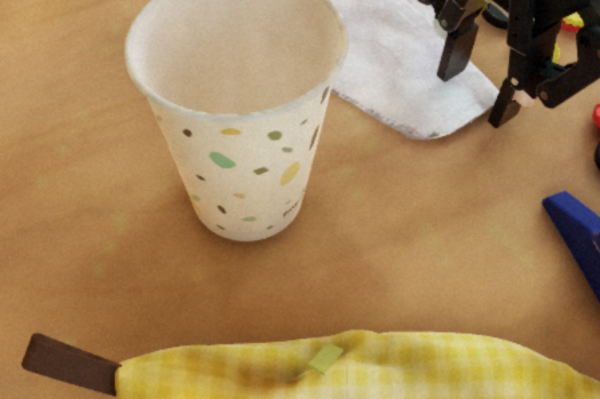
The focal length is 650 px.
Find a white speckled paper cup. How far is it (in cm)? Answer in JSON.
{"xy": [222, 64], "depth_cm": 30.6}
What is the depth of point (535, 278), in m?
0.294
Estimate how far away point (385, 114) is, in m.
0.354
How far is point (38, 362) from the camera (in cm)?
21.7
